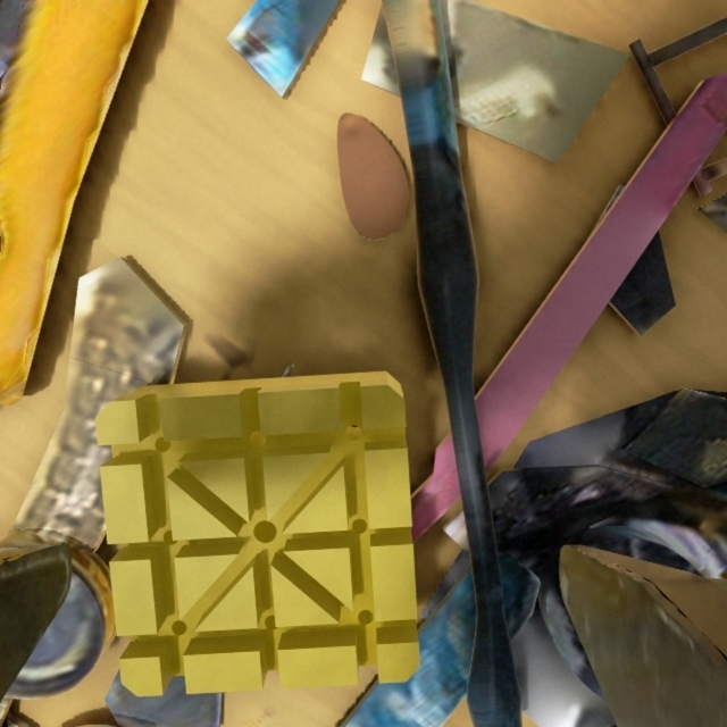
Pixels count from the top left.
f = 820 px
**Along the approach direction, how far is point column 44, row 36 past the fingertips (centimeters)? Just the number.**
4.6

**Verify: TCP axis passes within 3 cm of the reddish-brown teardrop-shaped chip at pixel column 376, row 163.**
No

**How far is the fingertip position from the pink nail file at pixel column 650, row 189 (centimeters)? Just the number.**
10.4

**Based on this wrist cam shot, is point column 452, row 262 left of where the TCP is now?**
No

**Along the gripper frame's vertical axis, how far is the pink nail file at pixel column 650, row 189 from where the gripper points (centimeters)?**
up 6.1

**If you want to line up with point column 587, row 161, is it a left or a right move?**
right

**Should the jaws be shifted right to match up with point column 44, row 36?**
No

